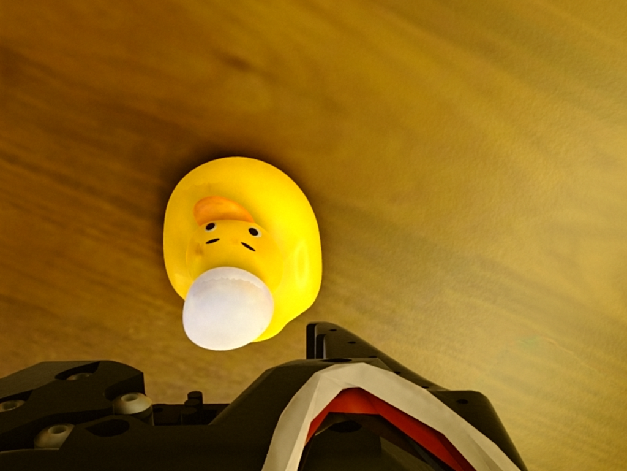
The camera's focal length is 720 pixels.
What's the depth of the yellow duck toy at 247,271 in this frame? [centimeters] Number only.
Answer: 18.9
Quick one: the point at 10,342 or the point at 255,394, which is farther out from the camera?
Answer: point at 10,342
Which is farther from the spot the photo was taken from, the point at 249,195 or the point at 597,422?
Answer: point at 597,422
